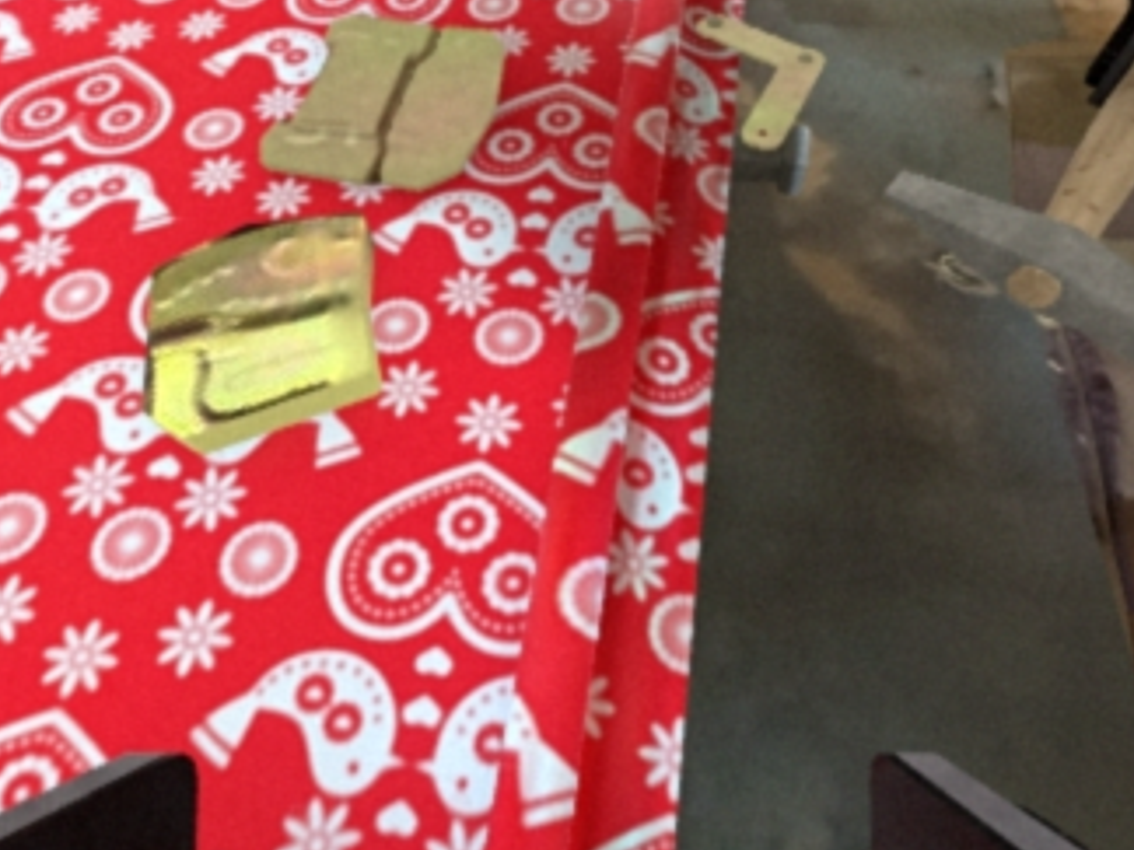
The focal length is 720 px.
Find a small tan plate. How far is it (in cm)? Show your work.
Position in the image: (369, 96)
Opposite edges: (308, 93), (493, 115)
Apparent span = √((493 − 308)² + (115 − 93)²) = 186 px
Physical span ≈ 6.3 cm
Distance = focal length × physical span ÷ apparent span = 720 × 6.3 ÷ 186 = 24.4 cm
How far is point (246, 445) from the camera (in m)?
0.197
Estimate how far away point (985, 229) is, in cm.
24.7
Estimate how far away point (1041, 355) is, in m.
0.350
